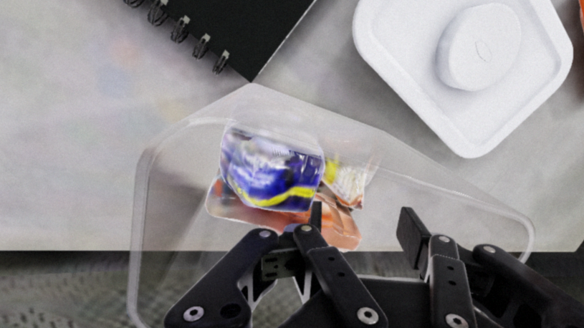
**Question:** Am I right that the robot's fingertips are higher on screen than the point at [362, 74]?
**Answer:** no

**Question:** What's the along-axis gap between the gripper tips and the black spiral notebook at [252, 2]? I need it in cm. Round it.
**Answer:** 4 cm

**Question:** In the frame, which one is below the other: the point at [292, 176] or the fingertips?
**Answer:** the fingertips

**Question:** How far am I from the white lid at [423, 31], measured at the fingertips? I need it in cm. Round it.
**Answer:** 13 cm

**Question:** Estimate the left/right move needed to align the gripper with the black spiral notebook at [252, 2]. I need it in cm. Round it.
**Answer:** left 7 cm

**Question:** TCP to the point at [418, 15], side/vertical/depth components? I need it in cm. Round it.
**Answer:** right 4 cm / up 12 cm / forward 5 cm

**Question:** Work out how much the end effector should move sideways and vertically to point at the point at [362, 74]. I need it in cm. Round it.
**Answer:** right 1 cm / up 9 cm

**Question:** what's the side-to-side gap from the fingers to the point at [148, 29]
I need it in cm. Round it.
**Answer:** left 14 cm

